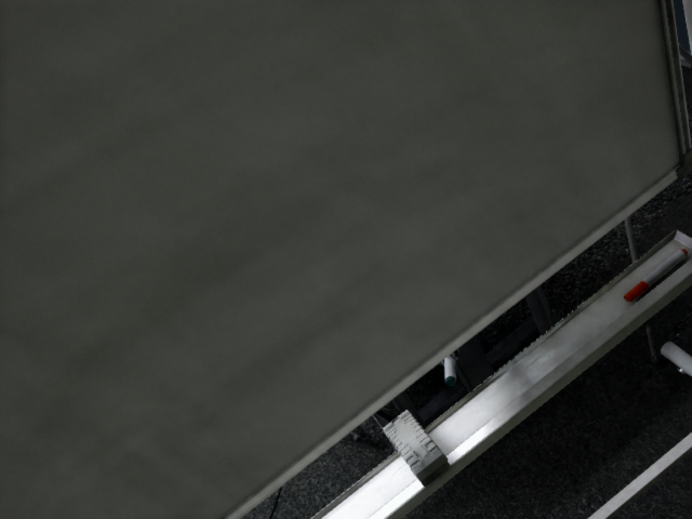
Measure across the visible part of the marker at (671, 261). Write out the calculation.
Physical span ~ 9.4 cm
Edge pixels: (645, 283), (686, 250)
Span in the image = sqrt((686 - 645)**2 + (283 - 250)**2) = 53 px
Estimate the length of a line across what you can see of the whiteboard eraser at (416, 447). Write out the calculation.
Physical span ~ 5.4 cm
Edge pixels: (403, 458), (430, 437)
Span in the image = sqrt((430 - 403)**2 + (458 - 437)**2) = 34 px
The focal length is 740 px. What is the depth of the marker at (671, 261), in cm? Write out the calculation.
Depth = focal length * physical span / span in the image = 740 * 9.4 / 53 = 131.2 cm
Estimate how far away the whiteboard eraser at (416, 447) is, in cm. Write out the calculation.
Depth = focal length * physical span / span in the image = 740 * 5.4 / 34 = 117.5 cm
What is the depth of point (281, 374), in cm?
96.6
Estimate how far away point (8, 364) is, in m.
0.777
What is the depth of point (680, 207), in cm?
223.2
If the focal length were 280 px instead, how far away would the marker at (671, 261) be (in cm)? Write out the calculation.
Depth = focal length * physical span / span in the image = 280 * 9.4 / 53 = 49.7 cm
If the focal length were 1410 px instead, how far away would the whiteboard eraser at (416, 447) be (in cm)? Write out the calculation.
Depth = focal length * physical span / span in the image = 1410 * 5.4 / 34 = 223.9 cm
